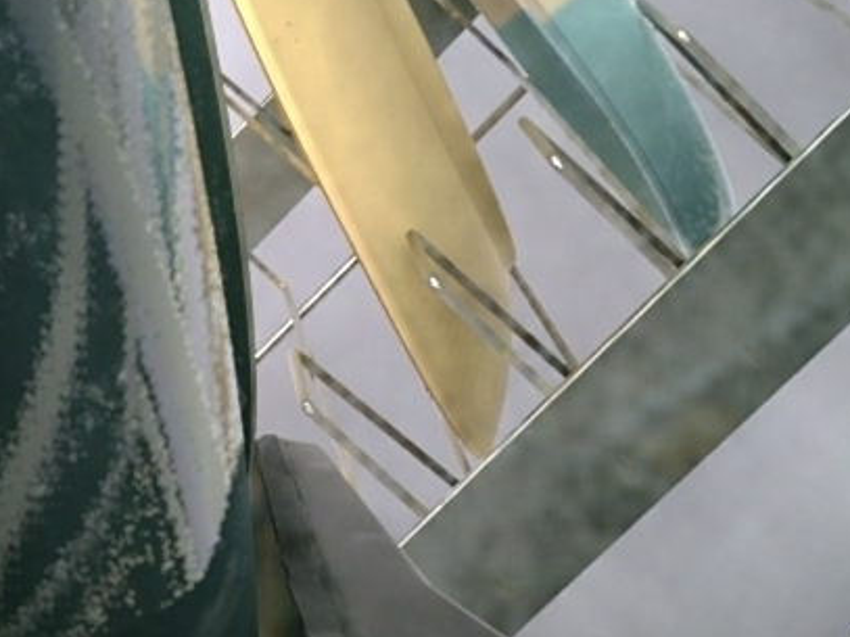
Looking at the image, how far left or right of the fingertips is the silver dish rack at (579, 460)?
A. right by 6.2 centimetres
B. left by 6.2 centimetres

A

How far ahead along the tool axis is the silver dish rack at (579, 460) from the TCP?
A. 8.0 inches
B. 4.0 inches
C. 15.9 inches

B

